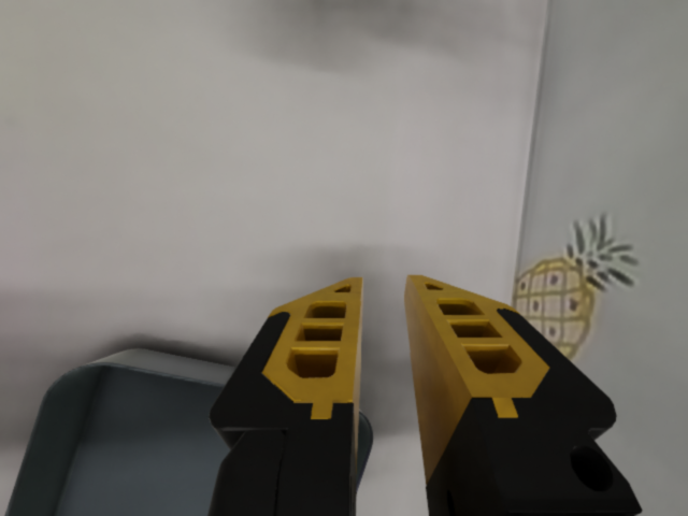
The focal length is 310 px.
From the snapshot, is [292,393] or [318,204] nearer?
[292,393]

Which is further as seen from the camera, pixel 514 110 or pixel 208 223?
pixel 514 110

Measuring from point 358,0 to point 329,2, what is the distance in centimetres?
2.2

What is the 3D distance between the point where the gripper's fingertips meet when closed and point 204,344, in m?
0.16

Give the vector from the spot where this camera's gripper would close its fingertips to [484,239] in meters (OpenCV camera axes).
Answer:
(0.104, -0.028, 0.142)

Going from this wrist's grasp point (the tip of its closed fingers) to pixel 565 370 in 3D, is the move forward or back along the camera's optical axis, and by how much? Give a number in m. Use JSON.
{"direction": "back", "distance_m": 0.057}

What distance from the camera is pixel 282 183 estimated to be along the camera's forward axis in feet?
0.73

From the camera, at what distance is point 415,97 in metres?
0.24

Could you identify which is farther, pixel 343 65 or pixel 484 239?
pixel 484 239

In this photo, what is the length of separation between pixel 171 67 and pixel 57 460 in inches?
9.63

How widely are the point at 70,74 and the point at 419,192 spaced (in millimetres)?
233

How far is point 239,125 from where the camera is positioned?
0.21m

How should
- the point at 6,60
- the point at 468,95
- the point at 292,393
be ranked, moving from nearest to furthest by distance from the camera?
the point at 292,393 → the point at 6,60 → the point at 468,95

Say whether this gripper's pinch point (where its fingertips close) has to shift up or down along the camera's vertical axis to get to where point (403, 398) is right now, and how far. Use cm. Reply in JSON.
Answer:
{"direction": "down", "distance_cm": 10.4}

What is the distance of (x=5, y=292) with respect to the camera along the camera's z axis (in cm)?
19.3

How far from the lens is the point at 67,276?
7.82 inches

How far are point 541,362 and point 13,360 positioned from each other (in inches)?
10.84

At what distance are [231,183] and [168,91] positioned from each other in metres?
0.07

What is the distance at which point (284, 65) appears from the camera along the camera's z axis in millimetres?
215

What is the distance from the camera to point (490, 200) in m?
0.26

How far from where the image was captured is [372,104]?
23.0 centimetres

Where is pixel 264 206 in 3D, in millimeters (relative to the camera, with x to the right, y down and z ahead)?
(-54, -35, 220)

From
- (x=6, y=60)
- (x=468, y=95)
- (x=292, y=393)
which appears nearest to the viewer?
(x=292, y=393)

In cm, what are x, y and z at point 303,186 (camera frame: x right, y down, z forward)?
(-2.8, -5.1, 22.5)

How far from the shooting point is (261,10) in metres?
0.21

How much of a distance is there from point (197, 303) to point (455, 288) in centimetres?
17.9

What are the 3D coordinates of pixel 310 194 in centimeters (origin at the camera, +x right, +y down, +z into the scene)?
(-2.4, -4.6, 22.6)
